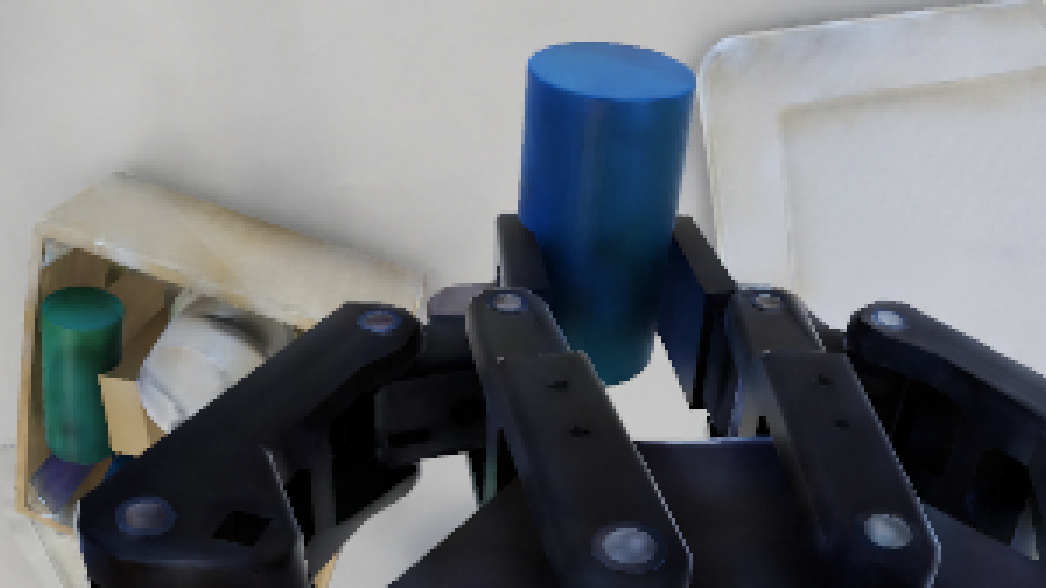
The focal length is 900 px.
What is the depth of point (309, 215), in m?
0.334
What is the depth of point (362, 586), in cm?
39.1
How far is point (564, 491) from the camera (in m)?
0.083
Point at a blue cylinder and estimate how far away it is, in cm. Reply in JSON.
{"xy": [575, 110], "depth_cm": 14.4}
